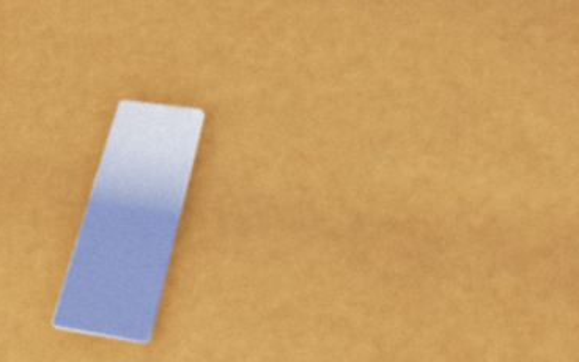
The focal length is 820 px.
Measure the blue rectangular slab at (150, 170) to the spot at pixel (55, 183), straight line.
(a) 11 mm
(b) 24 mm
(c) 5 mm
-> (b) 24 mm
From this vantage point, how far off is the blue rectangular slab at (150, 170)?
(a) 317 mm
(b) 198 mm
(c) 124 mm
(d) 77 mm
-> (b) 198 mm
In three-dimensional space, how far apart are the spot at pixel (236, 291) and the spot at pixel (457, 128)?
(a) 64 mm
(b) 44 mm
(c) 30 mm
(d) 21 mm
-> (a) 64 mm
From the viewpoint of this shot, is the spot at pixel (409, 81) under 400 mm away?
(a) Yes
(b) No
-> (a) Yes
